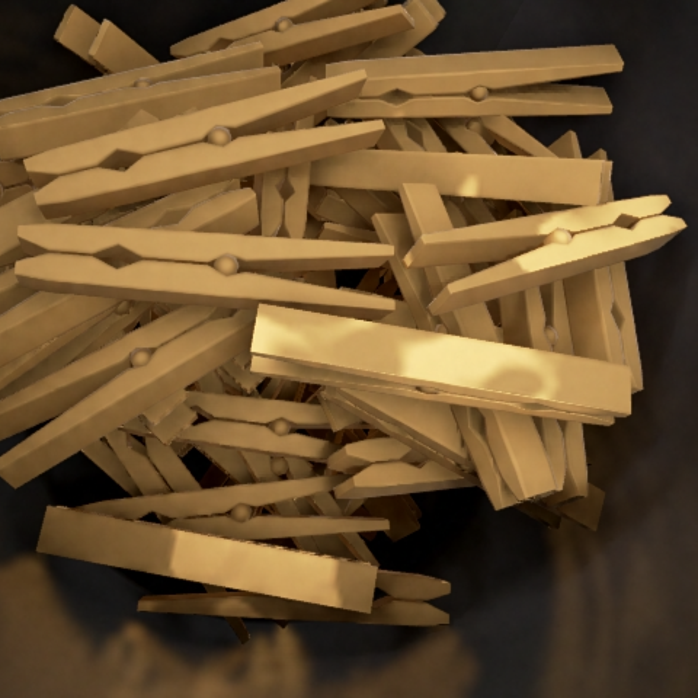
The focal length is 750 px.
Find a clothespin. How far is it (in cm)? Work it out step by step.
Location: (221, 277)
Edge pixels: (203, 305), (208, 232)
Size in pixels = √((208 - 203)² + (305 - 232)²) = 73 px
Real size ≈ 1.5 cm
Distance from the camera = focal length × real size / size in pixels = 750 × 1.5 / 73 = 15.4 cm
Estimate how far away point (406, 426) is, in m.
0.170
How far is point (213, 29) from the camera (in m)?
0.233
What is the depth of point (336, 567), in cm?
17.4
